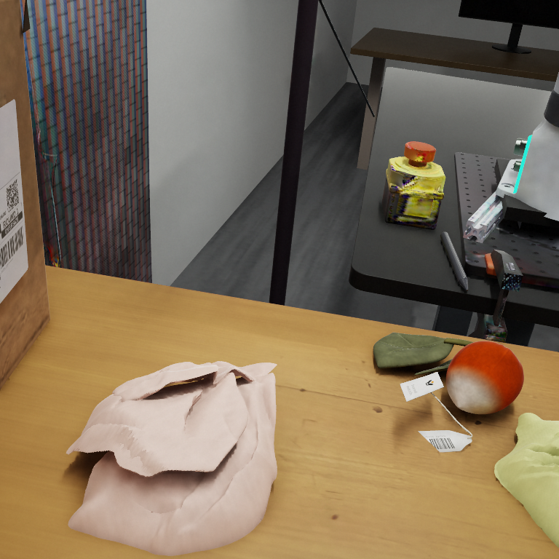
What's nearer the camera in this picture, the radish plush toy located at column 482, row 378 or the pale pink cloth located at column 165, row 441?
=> the pale pink cloth
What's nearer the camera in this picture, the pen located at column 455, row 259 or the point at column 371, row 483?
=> the point at column 371, row 483
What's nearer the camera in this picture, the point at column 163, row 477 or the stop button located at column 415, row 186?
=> the point at column 163, row 477
